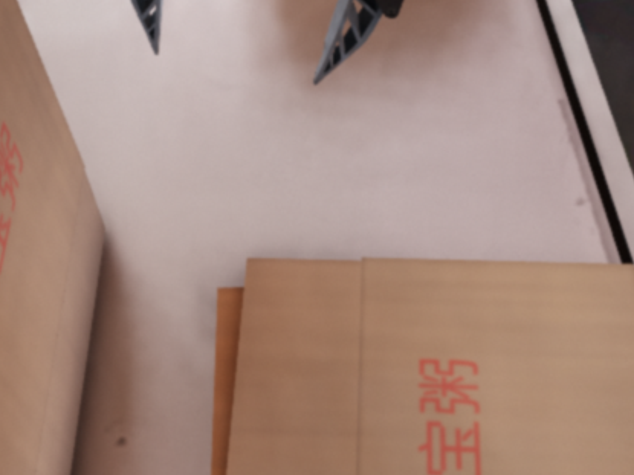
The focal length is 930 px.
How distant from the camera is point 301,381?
0.458 meters

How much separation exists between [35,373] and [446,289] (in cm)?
20.9

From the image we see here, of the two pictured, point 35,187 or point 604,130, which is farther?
point 604,130

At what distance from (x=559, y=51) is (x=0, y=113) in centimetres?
39.2

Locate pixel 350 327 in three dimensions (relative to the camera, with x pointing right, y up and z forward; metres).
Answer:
(0.017, -0.046, 0.472)

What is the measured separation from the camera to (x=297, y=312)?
0.478 m

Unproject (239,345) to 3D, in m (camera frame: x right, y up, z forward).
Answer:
(-0.039, -0.055, 0.469)

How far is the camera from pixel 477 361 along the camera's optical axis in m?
0.461

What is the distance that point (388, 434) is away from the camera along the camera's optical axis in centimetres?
44.2

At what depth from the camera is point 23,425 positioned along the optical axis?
0.414m

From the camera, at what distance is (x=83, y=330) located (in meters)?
0.518

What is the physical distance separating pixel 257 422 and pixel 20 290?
0.127 meters

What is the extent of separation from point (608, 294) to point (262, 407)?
0.187 m

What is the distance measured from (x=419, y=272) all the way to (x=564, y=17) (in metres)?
0.262

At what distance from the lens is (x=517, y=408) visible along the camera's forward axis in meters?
0.447

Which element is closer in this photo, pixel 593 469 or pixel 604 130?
pixel 593 469

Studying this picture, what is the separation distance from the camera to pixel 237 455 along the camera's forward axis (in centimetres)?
43.8

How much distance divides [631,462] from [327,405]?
0.474 feet

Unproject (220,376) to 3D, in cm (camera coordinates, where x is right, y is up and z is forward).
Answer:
(-4.9, -7.0, 46.6)

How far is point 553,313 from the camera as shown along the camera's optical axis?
1.554 feet
